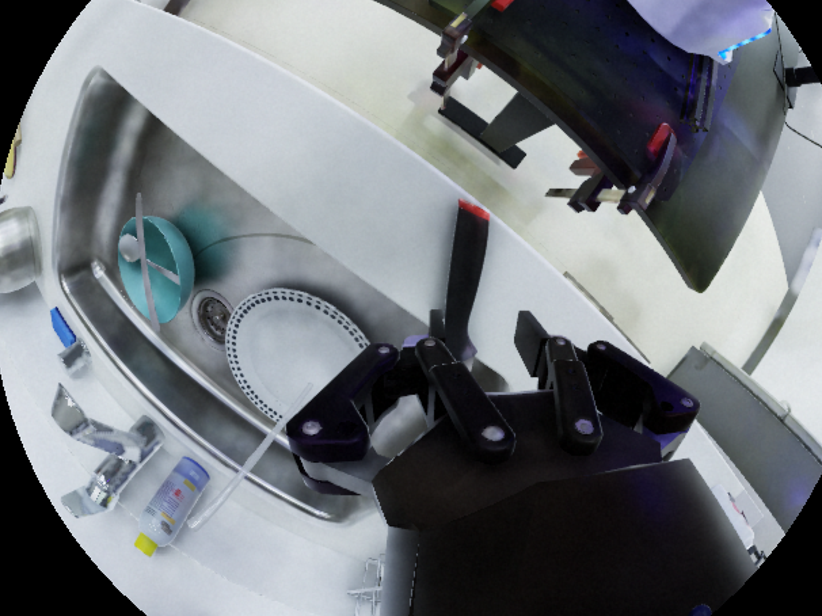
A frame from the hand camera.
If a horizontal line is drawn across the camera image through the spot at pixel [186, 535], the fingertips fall above it.
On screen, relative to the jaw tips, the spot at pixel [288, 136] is higher.
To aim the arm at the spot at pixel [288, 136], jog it 14 centimetres to the left and 12 centimetres up.
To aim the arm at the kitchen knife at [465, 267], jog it 0 centimetres to the left and 2 centimetres up.
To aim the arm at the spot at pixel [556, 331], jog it 8 centimetres to the right and 4 centimetres down.
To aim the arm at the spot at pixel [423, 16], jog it 3 centimetres to the left and 24 centimetres up.
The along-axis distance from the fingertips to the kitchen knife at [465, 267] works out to 5 centimetres.
